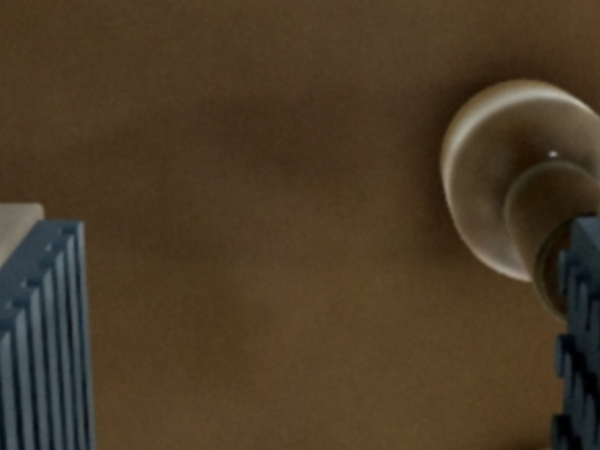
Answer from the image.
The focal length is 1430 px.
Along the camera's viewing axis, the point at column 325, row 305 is 257 mm out.
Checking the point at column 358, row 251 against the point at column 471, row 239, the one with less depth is the point at column 471, row 239.
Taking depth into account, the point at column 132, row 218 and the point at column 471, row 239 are 66 mm apart.
